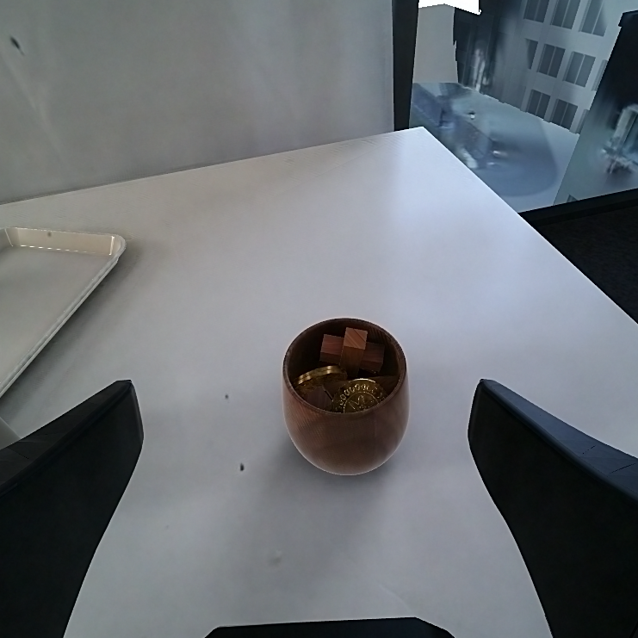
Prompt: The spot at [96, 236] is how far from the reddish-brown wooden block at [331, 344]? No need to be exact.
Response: 33 cm

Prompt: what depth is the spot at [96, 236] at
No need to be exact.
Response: 43 cm

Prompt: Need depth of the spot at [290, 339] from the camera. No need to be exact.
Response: 34 cm

